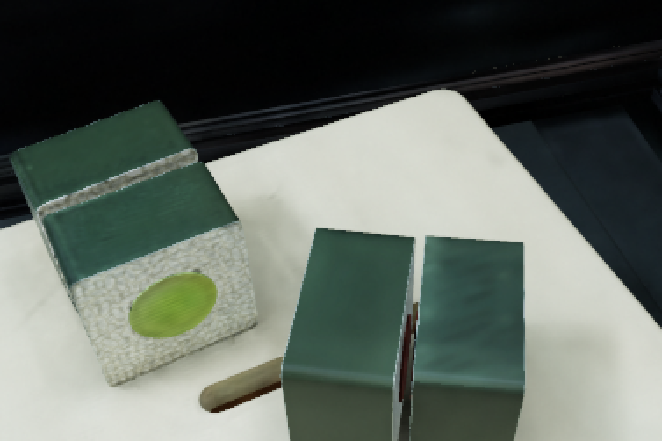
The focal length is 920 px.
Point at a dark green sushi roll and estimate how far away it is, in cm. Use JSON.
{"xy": [450, 378], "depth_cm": 16.6}
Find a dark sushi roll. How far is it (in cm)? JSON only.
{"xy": [348, 276], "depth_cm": 18.1}
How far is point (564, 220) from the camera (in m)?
0.241
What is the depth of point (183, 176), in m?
0.199
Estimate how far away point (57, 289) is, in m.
0.226
